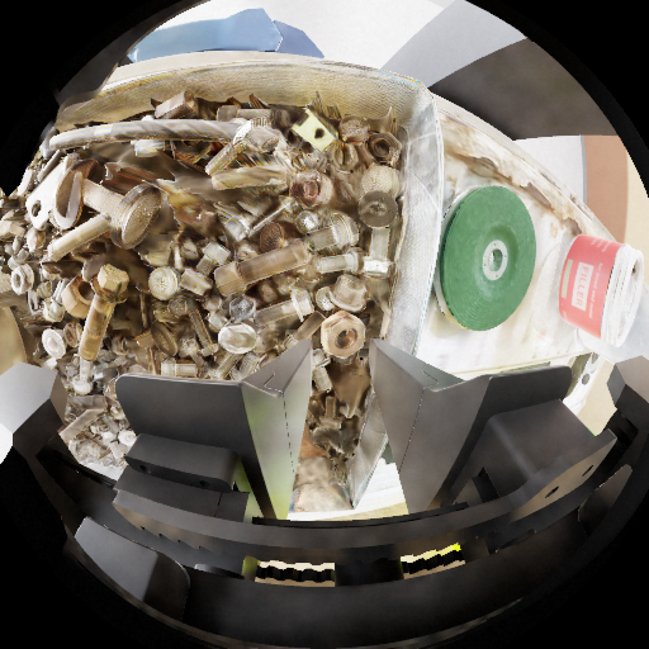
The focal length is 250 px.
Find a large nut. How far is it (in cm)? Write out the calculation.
Position in the image: (358, 332)
Opposite edges: (321, 332), (364, 336)
Size in pixels = sqrt((364 - 321)**2 + (336 - 332)**2) = 43 px
True size ~ 2.0 cm
Distance from the camera = focal length * true size / size in pixels = 250 * 2.0 / 43 = 11.6 cm
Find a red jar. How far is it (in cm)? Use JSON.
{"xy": [587, 279], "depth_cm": 13.9}
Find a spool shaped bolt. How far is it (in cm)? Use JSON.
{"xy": [131, 208], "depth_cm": 6.0}
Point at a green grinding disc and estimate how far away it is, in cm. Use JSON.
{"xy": [473, 294], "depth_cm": 13.9}
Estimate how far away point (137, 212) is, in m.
0.06
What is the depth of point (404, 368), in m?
0.07
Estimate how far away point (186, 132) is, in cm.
6.0
